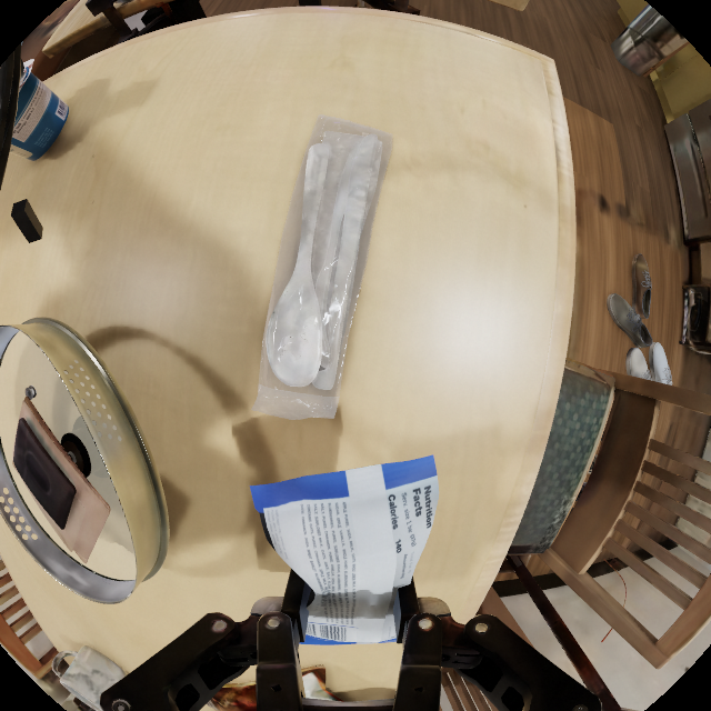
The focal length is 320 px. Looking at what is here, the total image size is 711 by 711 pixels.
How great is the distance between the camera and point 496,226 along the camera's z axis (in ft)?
0.591

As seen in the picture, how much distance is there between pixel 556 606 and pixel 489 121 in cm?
159.6

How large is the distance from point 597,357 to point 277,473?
1252 mm

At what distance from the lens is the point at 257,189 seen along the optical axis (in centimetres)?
17.7

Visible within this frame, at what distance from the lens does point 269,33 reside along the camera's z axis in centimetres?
16.2

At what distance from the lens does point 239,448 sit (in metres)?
0.192

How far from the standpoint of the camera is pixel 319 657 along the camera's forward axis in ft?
0.704

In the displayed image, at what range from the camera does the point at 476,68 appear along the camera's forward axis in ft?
0.548

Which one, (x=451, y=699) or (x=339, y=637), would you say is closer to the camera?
(x=339, y=637)

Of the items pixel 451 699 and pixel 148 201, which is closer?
pixel 148 201

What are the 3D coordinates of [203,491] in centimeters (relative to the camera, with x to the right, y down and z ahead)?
(-10.9, 9.8, 19.5)

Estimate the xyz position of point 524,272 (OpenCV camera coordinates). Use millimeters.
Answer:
(112, -55, 183)

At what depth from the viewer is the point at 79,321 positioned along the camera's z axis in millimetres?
183

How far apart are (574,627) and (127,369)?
1.576m

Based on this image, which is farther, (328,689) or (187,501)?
(328,689)

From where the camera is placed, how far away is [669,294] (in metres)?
0.946

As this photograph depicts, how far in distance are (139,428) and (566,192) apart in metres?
0.319

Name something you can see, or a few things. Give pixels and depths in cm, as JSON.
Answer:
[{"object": "chair", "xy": [590, 526], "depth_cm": 48.9}, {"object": "grey shoe", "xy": [634, 333], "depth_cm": 91.0}, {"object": "plastic cutlery", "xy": [361, 159], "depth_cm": 16.7}, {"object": "pink rectangular slab", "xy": [62, 507], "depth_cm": 13.4}]
